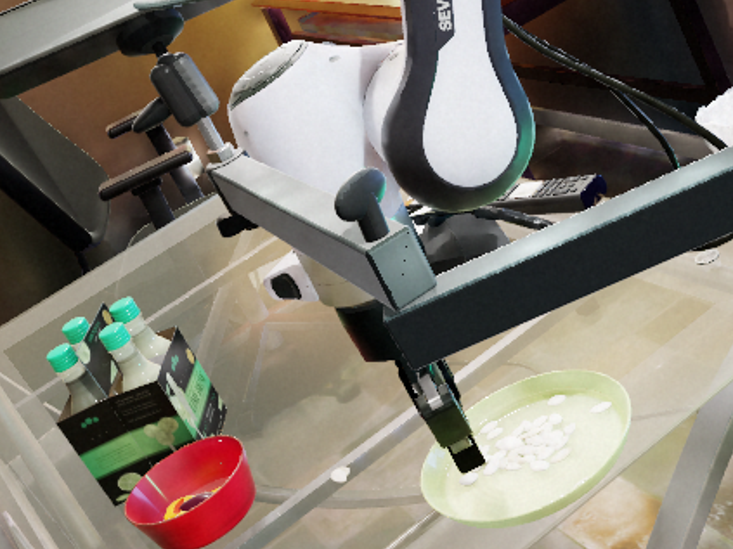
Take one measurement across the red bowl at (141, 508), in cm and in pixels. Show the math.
Physical size ≈ 10.7 cm
Edge pixels: (142, 531), (247, 461)
Size in the image = sqrt((247 - 142)^2 + (531 - 461)^2) = 126 px
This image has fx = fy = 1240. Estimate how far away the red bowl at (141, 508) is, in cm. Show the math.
Distance = focal length * physical size / size in the image = 1240 * 10.7 / 126 = 105.3 cm
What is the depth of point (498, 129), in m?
0.79
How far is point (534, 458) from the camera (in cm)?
101.8
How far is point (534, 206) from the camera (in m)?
1.43
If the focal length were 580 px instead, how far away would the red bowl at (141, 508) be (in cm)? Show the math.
Distance = focal length * physical size / size in the image = 580 * 10.7 / 126 = 49.3 cm
